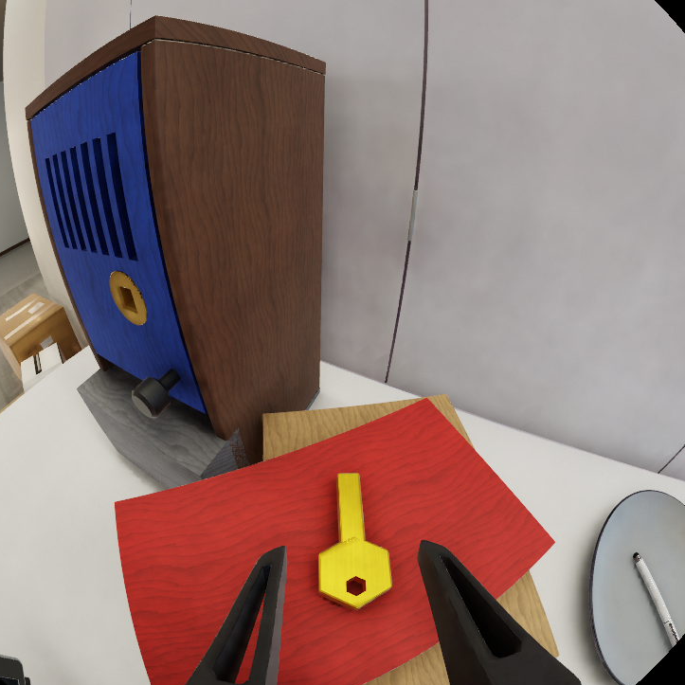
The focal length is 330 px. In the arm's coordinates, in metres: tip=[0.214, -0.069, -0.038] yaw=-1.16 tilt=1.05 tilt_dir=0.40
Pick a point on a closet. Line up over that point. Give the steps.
Closet: pixel (164, 283)
Spot straight below the gripper: (346, 577)
Error right in the picture ≈ -0.083 m
Error up in the picture ≈ 0.095 m
Picture right, in the arm's axes = (cos(yaw), sin(yaw)) = (cos(-1.16), sin(-1.16)) = (0.399, -0.917)
Picture up, in the arm's axes = (-sin(yaw), cos(yaw)) = (0.917, 0.399)
Move = error right · picture right + error up · picture up = -0.083 · (0.399, -0.917) + 0.095 · (0.917, 0.399) = (0.054, 0.114) m
New position = tip + move = (0.214, -0.069) + (0.054, 0.114) = (0.268, 0.045) m
Distance to move = √(0.054² + 0.114²) = 0.126 m
Lined up already (within 0.02 m)? 0.126 ≥ 0.02, so no
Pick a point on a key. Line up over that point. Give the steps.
Key: pixel (352, 547)
Spot straight below the gripper: (346, 577)
Error right in the picture ≈ 0.003 m
Error up in the picture ≈ 0.014 m
Picture right, in the arm's axes = (cos(yaw), sin(yaw)) = (cos(-1.16), sin(-1.16)) = (0.399, -0.917)
Picture up, in the arm's axes = (-sin(yaw), cos(yaw)) = (0.917, 0.399)
Move = error right · picture right + error up · picture up = 0.003 · (0.399, -0.917) + 0.014 · (0.917, 0.399) = (0.014, 0.003) m
New position = tip + move = (0.214, -0.069) + (0.014, 0.003) = (0.228, -0.066) m
Distance to move = √(0.014² + 0.003²) = 0.014 m
Lined up already (within 0.02 m)? 0.014 < 0.02, so yes
